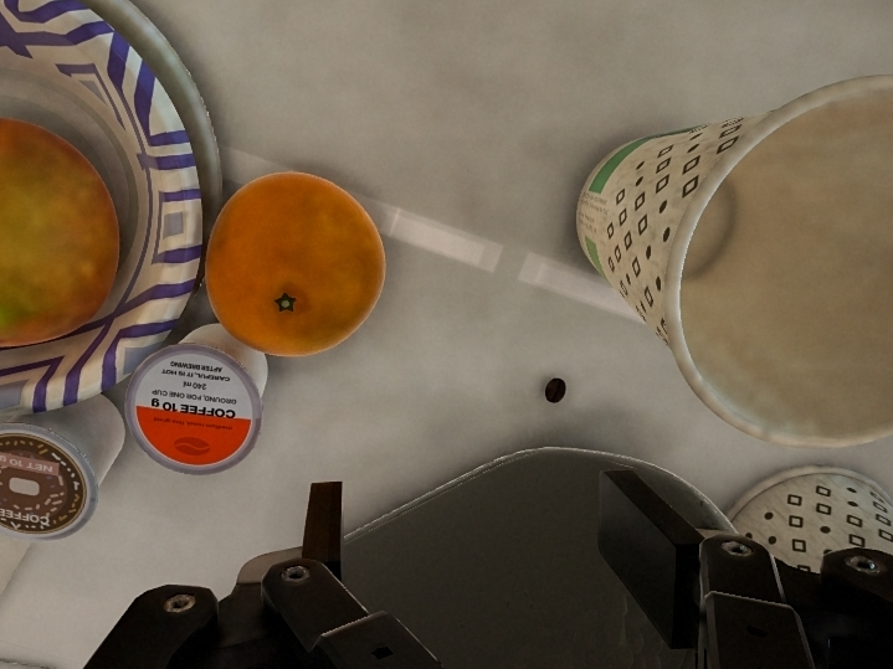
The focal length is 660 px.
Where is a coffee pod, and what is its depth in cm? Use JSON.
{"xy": [35, 472], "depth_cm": 23.2}
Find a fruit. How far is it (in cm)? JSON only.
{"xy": [30, 220], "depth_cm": 19.7}
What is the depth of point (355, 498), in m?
0.29
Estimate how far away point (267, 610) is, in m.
0.11
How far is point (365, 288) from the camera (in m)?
0.22
